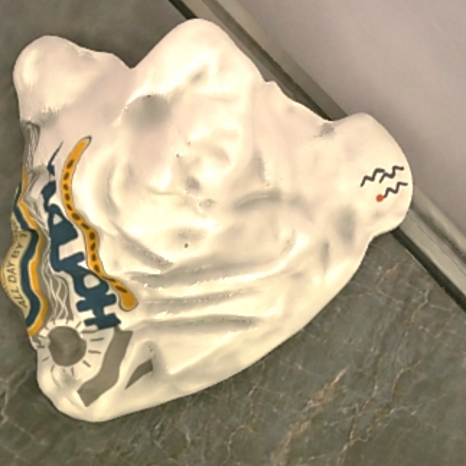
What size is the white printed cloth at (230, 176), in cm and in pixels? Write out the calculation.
Physical span ≈ 25.7 cm
Edges: (8, 251), (382, 126)
Span in pixels = sqrt((382 - 8)^2 + (251 - 126)^2) = 394 px
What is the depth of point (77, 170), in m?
1.24
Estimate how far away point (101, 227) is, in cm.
123.5
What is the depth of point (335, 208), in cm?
131.3
